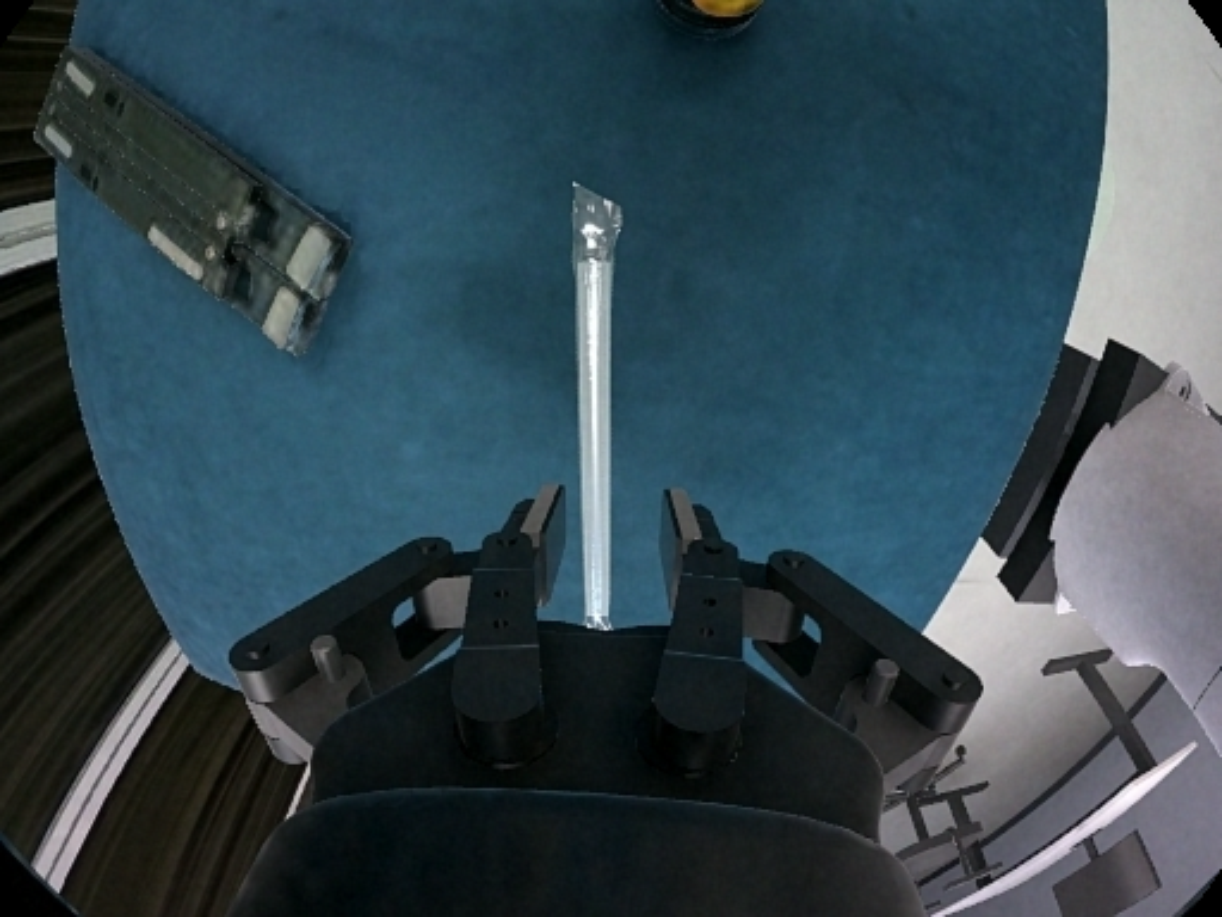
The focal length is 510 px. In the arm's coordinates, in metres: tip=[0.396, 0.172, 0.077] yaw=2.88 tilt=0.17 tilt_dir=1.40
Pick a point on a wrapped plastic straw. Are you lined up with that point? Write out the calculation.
Wrapped plastic straw: pixel (595, 278)
Spot straight below the gripper: (615, 427)
Gap right in the picture ≈ -0.009 m
Gap up in the picture ≈ 0.066 m
Picture right, in the arm's axes = (cos(yaw), sin(yaw)) = (cos(2.88), sin(2.88)) = (-0.966, 0.259)
Picture up, in the arm's axes = (-sin(yaw), cos(yaw)) = (-0.259, -0.966)
Move = gap right · picture right + gap up · picture up = -0.009 · (-0.966, 0.259) + 0.066 · (-0.259, -0.966) = (-0.008, -0.066) m
Goal = tip + move = (0.396, 0.172) + (-0.008, -0.066) = (0.388, 0.106) m
Distance to move = √((-0.008)² + (-0.066)²) = 0.066 m
Lined up (within 0.02 m)? 0.066 ≥ 0.02, so no
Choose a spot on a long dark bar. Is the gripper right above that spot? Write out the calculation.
Long dark bar: pixel (275, 261)
Spot straight below the gripper: (615, 427)
Gap right in the picture ≈ -0.147 m
Gap up in the picture ≈ 0.081 m
Picture right, in the arm's axes = (cos(yaw), sin(yaw)) = (cos(2.88), sin(2.88)) = (-0.966, 0.259)
Picture up, in the arm's axes = (-sin(yaw), cos(yaw)) = (-0.259, -0.966)
Move = gap right · picture right + gap up · picture up = -0.147 · (-0.966, 0.259) + 0.081 · (-0.259, -0.966) = (0.121, -0.116) m
Goal = tip + move = (0.396, 0.172) + (0.121, -0.116) = (0.517, 0.056) m
Distance to move = √(0.121² + (-0.116)²) = 0.168 m
Lined up (within 0.02 m)? 0.168 ≥ 0.02, so no
